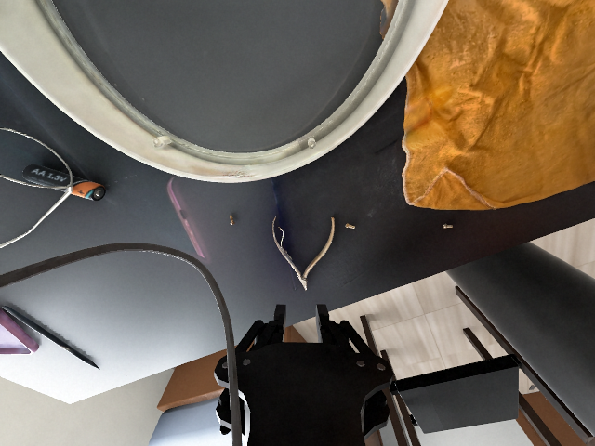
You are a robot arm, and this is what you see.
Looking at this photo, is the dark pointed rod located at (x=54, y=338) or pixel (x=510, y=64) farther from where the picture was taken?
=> The dark pointed rod located at (x=54, y=338).
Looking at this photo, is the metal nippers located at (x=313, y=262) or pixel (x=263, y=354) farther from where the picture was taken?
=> The metal nippers located at (x=313, y=262).
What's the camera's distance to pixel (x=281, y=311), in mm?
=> 160 millimeters.
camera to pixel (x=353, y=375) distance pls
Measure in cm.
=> 9.9 centimeters.
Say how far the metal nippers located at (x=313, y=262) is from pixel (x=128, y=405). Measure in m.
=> 1.973 meters.
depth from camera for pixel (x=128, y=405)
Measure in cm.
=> 132.9 centimeters.
